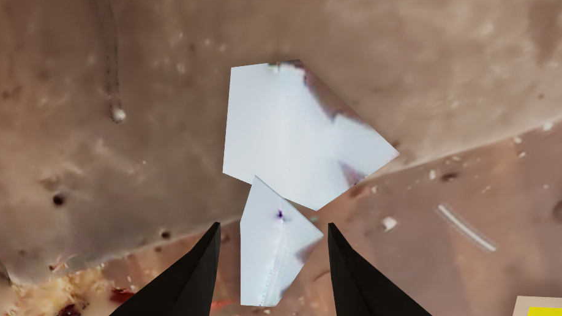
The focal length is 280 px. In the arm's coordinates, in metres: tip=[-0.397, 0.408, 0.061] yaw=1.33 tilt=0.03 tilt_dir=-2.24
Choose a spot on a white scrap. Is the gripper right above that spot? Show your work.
White scrap: at (270, 232)
Spot straight below the gripper: (275, 235)
Gap right in the picture ≈ -0.003 m
Gap up in the picture ≈ 0.002 m
Picture right, in the arm's axes = (cos(yaw), sin(yaw)) = (cos(1.33), sin(1.33)) = (0.238, 0.971)
Picture up, in the arm's axes = (-sin(yaw), cos(yaw)) = (-0.971, 0.238)
Move = gap right · picture right + gap up · picture up = -0.003 · (0.238, 0.971) + 0.002 · (-0.971, 0.238) = (-0.003, -0.002) m
Goal = tip + move = (-0.397, 0.408) + (-0.003, -0.002) = (-0.400, 0.406) m
Distance to move = √((-0.003)² + (-0.002)²) = 0.004 m
Lined up (within 0.02 m)? 0.004 < 0.02, so yes
